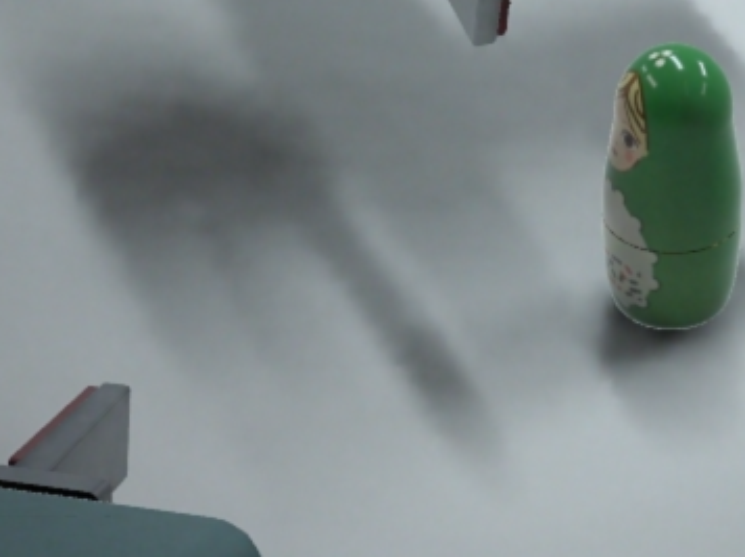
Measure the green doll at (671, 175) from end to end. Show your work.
True span ≈ 4.6 cm
Endpoints: (671, 43), (671, 251)
Apparent span = 251 - 43 = 208 px
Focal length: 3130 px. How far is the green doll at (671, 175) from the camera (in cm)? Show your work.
Distance = focal length * true span / apparent span = 3130 * 4.6 / 208 = 69.2 cm
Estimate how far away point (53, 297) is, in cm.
70.8
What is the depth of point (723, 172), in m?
0.682
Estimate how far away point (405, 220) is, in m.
0.735
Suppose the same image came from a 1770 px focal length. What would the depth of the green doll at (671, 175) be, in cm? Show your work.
Distance = focal length * true span / apparent span = 1770 * 4.6 / 208 = 39.1 cm
